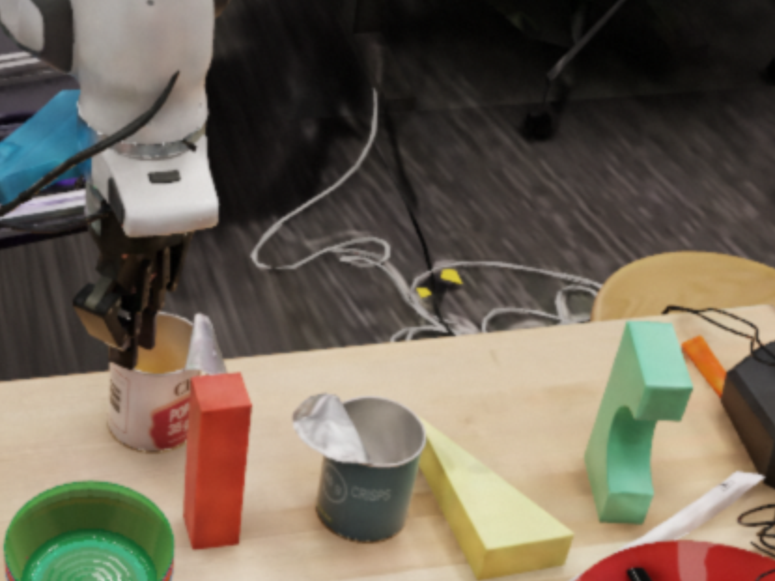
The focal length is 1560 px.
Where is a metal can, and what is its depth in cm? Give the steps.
Location: (387, 443)
Opposite edges: (350, 541), (360, 396)
Apparent size = sqrt((360 - 350)^2 + (541 - 396)^2) = 145 px
True size: about 11.3 cm
Distance from the camera = focal length * true size / apparent size = 1560 * 11.3 / 145 = 121.6 cm
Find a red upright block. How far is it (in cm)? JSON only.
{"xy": [217, 400], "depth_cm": 110.4}
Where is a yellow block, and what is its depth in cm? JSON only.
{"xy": [523, 531], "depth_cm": 118.7}
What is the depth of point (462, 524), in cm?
120.9
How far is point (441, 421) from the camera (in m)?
1.32
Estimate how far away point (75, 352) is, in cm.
285.0
